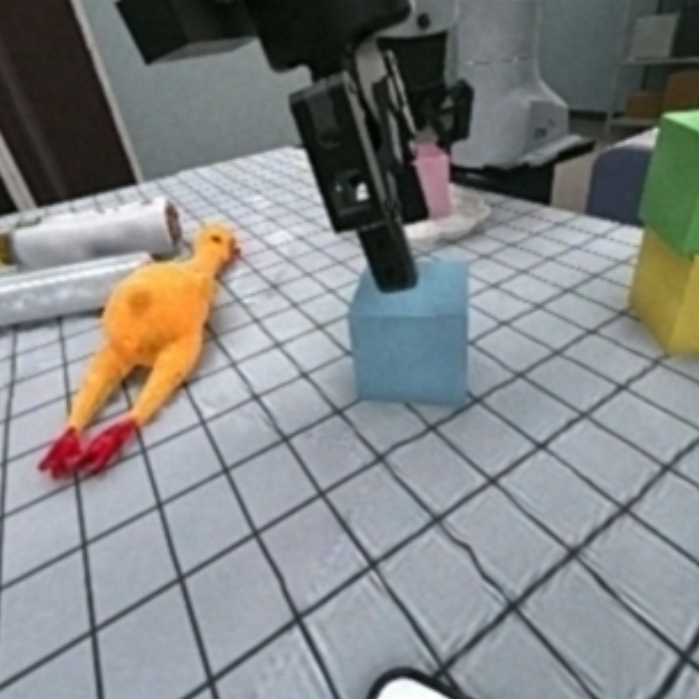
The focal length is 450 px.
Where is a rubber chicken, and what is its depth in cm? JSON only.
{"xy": [156, 326], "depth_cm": 32.6}
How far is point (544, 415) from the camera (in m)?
0.27
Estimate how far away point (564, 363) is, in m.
0.31
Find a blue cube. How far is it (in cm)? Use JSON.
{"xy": [427, 360], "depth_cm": 27.1}
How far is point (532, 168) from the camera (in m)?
0.67
